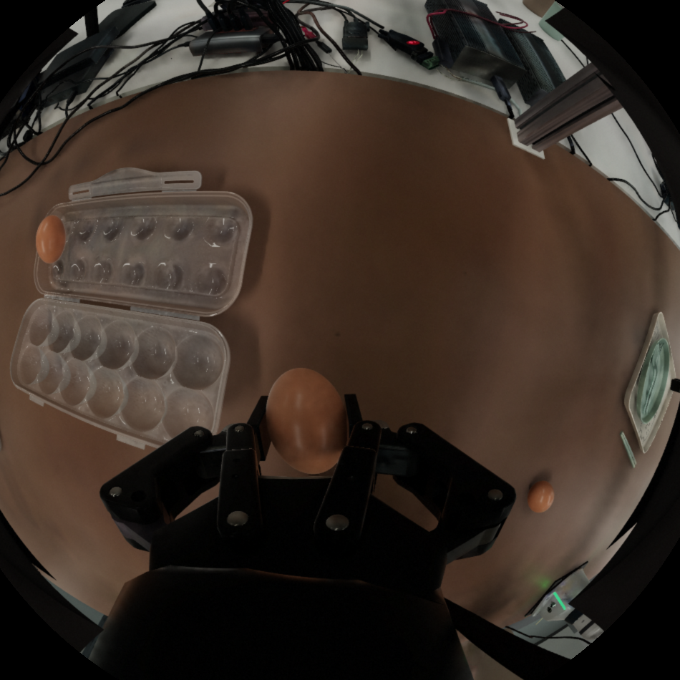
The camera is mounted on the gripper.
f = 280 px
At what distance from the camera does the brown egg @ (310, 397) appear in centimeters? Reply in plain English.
I'd say 12.8 cm.
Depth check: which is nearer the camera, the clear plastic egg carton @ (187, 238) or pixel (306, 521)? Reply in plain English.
Should be pixel (306, 521).
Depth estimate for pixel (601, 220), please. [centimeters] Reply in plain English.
Its depth is about 26.9 cm.
